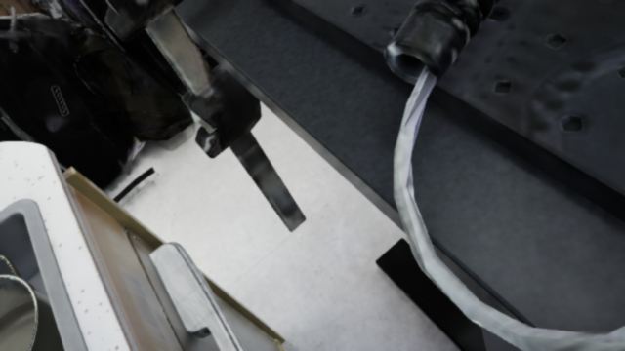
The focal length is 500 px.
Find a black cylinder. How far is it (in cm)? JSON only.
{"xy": [422, 45], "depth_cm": 13.8}
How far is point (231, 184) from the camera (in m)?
1.17
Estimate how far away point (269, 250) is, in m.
1.03
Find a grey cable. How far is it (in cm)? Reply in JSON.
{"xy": [558, 339], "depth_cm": 9.2}
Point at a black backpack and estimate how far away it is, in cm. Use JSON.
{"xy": [131, 94], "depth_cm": 120.6}
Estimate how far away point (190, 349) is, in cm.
45.9
